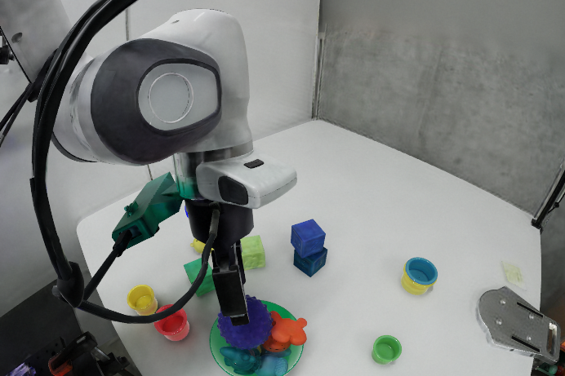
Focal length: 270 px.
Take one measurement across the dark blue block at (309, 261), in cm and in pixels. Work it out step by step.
Actual span: about 7.5 cm
Opposite edges: (293, 263), (325, 261)
Apparent span = sqrt((325 - 293)^2 + (263 - 261)^2) = 32 px
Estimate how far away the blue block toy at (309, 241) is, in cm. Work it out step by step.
Actual span: about 7.3 cm
Opposite edges: (302, 221), (314, 253)
Apparent span = sqrt((314 - 302)^2 + (253 - 221)^2) = 34 px
Depth = focal length * actual span / apparent span = 270 * 7.3 / 34 = 58.0 cm
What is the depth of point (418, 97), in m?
1.018
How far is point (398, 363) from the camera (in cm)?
43.1
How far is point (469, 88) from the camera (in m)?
0.863
